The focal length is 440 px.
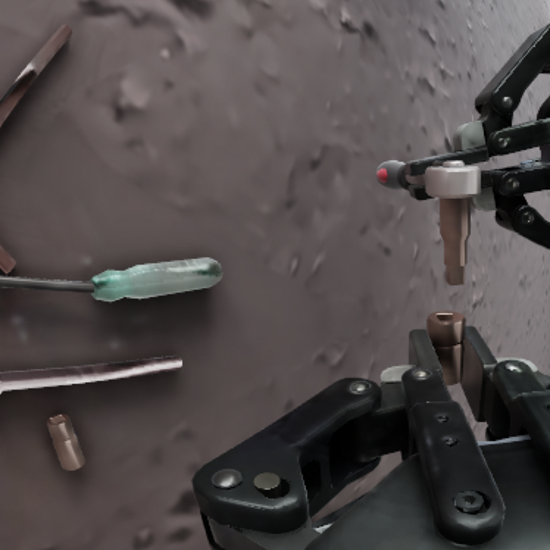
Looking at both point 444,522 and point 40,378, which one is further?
point 40,378

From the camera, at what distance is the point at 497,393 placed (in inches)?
4.44

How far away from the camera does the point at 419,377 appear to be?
11.6 cm

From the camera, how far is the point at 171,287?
0.713ft

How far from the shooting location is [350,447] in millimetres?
116

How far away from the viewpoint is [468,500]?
0.064 metres

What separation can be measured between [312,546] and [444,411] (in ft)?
0.142

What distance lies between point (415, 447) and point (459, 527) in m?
0.036

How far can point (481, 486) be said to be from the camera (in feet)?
0.215

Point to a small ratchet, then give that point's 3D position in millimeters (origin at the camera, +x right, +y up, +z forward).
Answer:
[443, 174], at (59, 35, 145)

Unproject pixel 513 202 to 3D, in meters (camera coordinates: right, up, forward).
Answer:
(0.112, 0.033, 0.184)

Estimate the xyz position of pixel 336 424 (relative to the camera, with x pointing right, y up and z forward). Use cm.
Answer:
(1.4, -3.7, 10.3)

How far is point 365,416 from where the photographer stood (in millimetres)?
112

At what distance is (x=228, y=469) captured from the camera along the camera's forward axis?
0.281 feet

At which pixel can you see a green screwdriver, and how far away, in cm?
[119, 284], 19.7 cm

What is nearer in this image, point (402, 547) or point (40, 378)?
point (402, 547)

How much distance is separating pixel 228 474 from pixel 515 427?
0.222 feet

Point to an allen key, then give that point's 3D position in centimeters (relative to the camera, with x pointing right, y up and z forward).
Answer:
(37, 63), at (-10.9, 8.8, 16.2)

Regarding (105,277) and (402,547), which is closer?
(402,547)

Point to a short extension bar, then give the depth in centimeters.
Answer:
(455, 241), 15.4 centimeters

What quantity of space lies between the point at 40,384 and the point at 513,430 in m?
0.181
